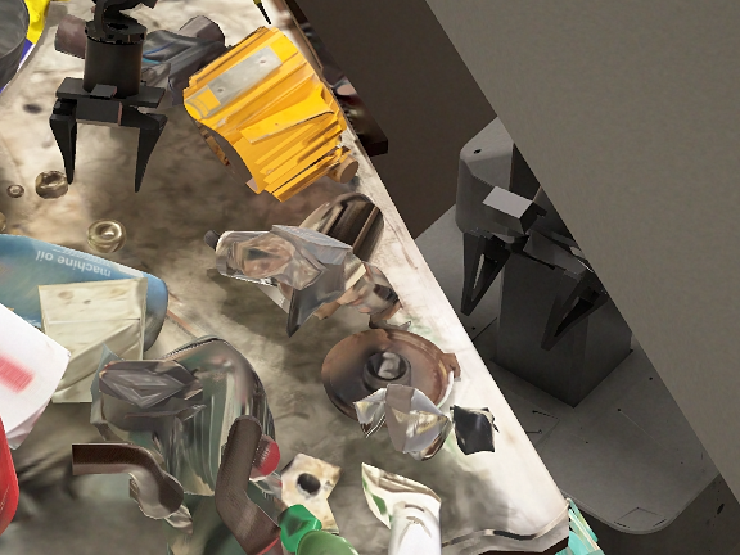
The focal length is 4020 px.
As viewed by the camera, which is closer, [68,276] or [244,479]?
[244,479]

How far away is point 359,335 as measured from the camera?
13.153ft

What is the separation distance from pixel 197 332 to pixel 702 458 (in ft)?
2.709

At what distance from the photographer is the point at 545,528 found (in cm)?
383.5

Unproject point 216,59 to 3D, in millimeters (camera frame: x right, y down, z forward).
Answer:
(-157, -223, 4115)

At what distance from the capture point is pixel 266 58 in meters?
4.086

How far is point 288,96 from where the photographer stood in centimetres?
407.6

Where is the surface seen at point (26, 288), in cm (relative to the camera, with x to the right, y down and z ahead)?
(-33.3, 1.1, 390.0)

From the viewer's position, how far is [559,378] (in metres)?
4.642

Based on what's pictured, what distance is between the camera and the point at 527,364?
466.5 centimetres

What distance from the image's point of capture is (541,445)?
4.613 meters

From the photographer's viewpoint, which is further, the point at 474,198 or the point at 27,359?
the point at 474,198

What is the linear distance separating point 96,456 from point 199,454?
0.696 feet

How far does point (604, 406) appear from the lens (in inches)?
183.47

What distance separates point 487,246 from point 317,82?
383mm

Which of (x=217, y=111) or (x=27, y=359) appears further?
(x=217, y=111)

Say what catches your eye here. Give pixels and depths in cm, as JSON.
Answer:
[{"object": "small metal ring", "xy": [95, 230], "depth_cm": 410.1}, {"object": "yellow motor casing", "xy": [287, 129], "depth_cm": 404.2}]
